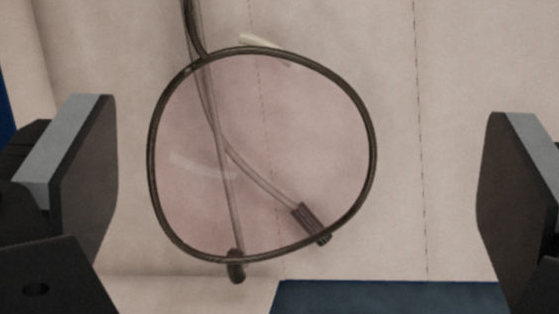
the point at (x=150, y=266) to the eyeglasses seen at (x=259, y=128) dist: 69 mm.
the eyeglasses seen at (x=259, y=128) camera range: 193 mm.
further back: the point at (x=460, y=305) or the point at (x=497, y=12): The point at (x=460, y=305).
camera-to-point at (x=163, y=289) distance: 239 mm.
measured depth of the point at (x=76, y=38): 217 mm.
